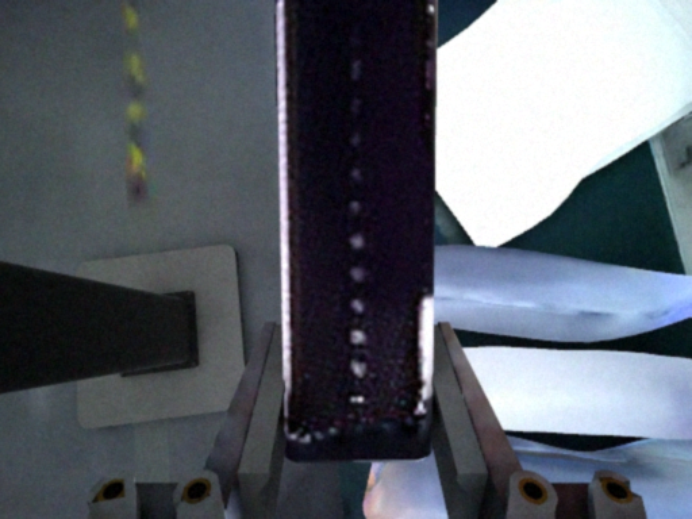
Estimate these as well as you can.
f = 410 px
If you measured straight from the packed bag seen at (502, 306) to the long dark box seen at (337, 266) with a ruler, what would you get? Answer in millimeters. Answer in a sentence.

The straight-line distance between the packed bag seen at (502, 306) and the long dark box seen at (337, 266) is 148 mm.

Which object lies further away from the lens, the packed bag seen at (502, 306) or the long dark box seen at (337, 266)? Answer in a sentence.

Between the packed bag seen at (502, 306) and the long dark box seen at (337, 266), the more distant from the lens is the packed bag.

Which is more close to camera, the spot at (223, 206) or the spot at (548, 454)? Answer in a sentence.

Of the two, the spot at (223, 206) and the spot at (548, 454), the one nearest the camera is the spot at (548, 454).

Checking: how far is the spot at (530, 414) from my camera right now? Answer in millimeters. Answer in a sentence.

The camera is separated from the spot at (530, 414) by 210 mm.

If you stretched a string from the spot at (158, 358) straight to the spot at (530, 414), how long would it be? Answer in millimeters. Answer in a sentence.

The actual distance between the spot at (158, 358) and the spot at (530, 414) is close to 815 mm.

